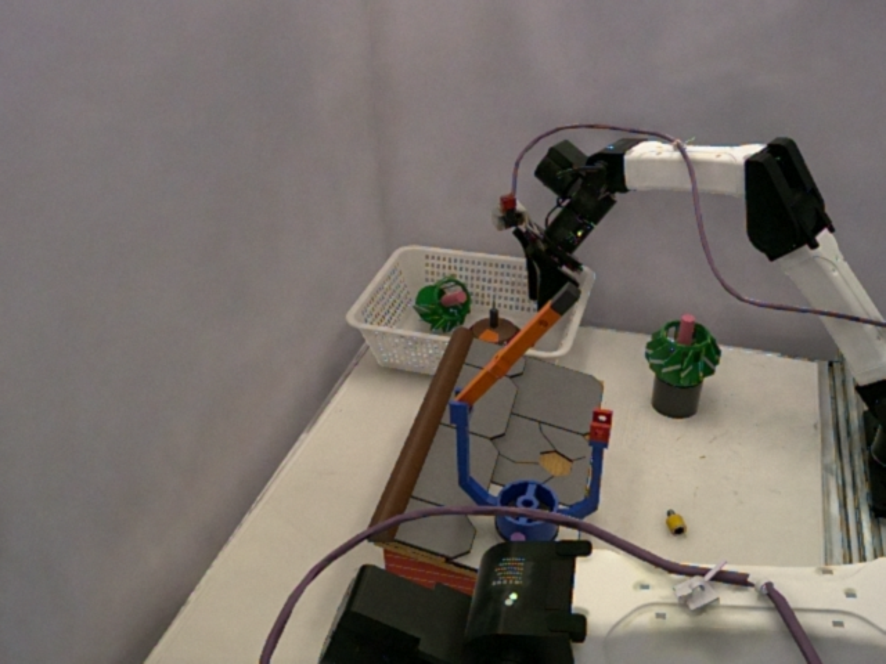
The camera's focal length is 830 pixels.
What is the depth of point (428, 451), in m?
0.949
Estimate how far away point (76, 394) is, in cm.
80.3
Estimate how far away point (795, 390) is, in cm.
125.6
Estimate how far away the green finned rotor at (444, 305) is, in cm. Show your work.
True size ≈ 9.4 cm
Edge pixels: (421, 317), (469, 293)
Apparent size = √((469 - 421)² + (317 - 293)²) = 54 px
Depth = focal length × true size / apparent size = 830 × 9.4 / 54 = 144.5 cm
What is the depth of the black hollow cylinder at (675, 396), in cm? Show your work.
True size ≈ 6.7 cm
Edge pixels: (652, 395), (700, 399)
Apparent size = √((700 - 652)² + (399 - 395)²) = 48 px
Depth = focal length × true size / apparent size = 830 × 6.7 / 48 = 115.9 cm
